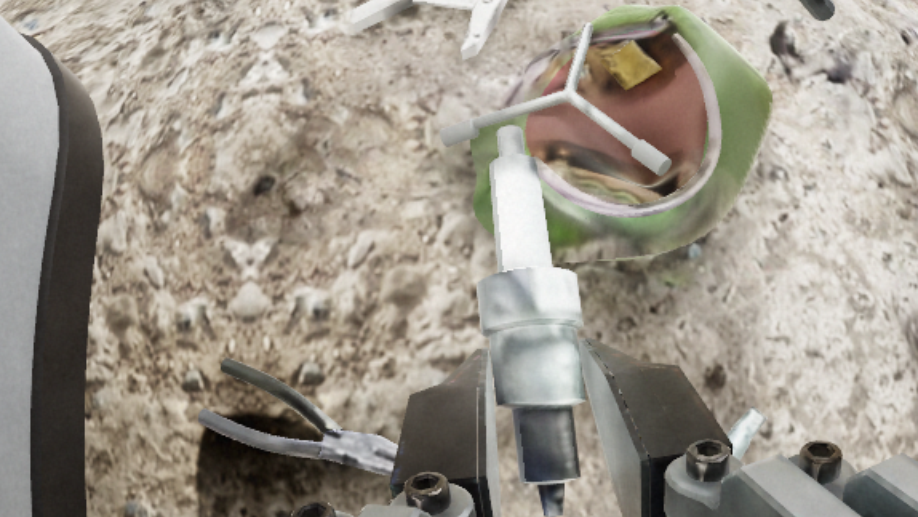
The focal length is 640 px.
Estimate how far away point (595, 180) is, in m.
0.33
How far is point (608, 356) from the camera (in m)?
0.12
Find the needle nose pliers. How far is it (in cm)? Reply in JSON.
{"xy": [383, 461], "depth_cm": 33.4}
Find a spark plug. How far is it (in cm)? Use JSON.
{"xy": [517, 306], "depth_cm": 12.5}
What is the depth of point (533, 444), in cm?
12.4
